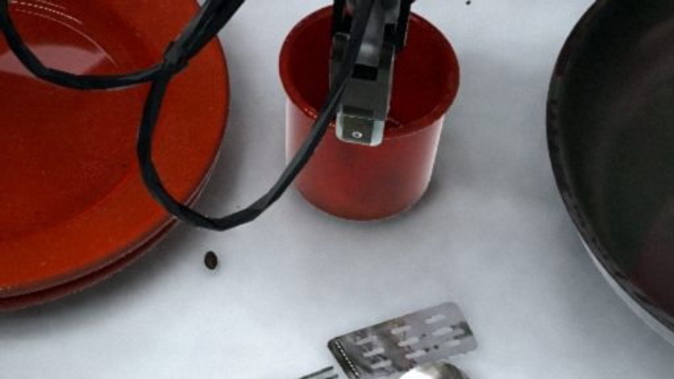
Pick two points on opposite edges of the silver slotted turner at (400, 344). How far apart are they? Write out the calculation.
True size ≈ 7.2 cm
Endpoints: (338, 364), (468, 324)
Size in the image = √((468 − 338)² + (364 − 324)²) = 136 px
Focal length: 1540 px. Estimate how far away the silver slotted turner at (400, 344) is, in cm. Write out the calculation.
Distance from the camera = focal length × true size ÷ size in the image = 1540 × 7.2 ÷ 136 = 81.5 cm
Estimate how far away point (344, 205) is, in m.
0.807
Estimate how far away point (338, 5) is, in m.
0.651
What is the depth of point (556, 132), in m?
0.802
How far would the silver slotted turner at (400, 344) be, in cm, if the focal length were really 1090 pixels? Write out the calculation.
Distance from the camera = focal length × true size ÷ size in the image = 1090 × 7.2 ÷ 136 = 57.7 cm
